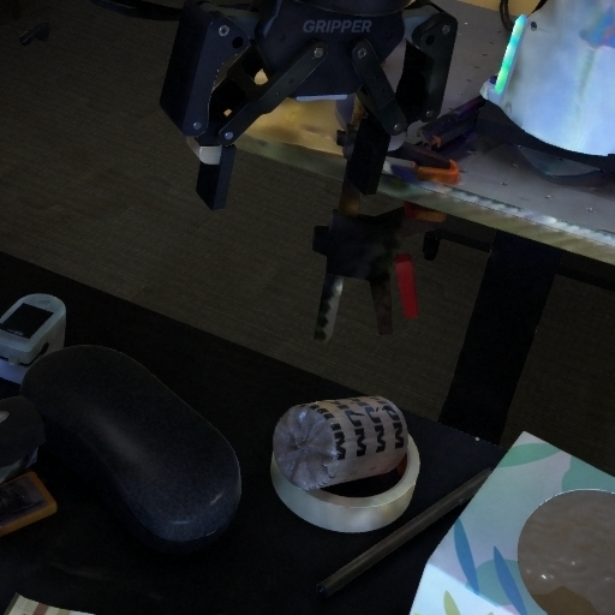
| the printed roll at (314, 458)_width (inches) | 1.9 |
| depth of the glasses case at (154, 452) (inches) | 23.1 |
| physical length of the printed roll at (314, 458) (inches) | 3.5 |
